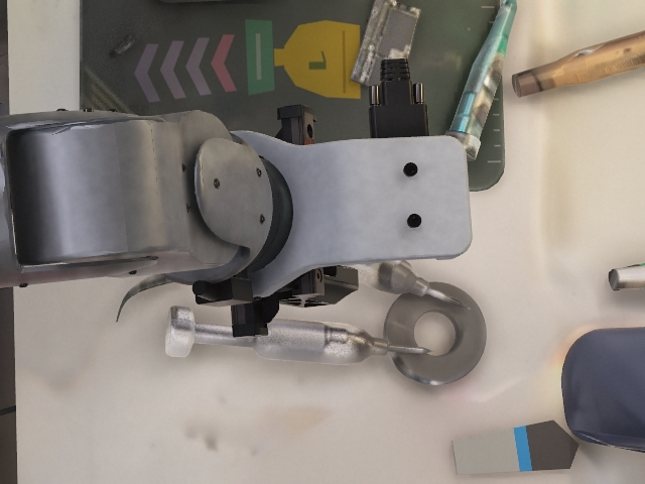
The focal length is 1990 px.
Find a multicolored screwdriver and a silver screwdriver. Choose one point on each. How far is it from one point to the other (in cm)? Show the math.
Multicolored screwdriver: at (475, 113), depth ≈ 95.9 cm
Silver screwdriver: at (345, 342), depth ≈ 93.3 cm
Offset in the image plane ≈ 12.6 cm
Depth offset = 95.9 - 93.3 = 2.6 cm
Total distance = √(offset in the image plane² + depth offset²) = √(12.6² + 2.6²) = 12.9 cm
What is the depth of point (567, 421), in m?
0.962
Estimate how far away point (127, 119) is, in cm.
65.6
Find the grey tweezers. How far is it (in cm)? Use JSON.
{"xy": [158, 280], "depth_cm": 93.5}
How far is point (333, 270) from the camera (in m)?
0.838
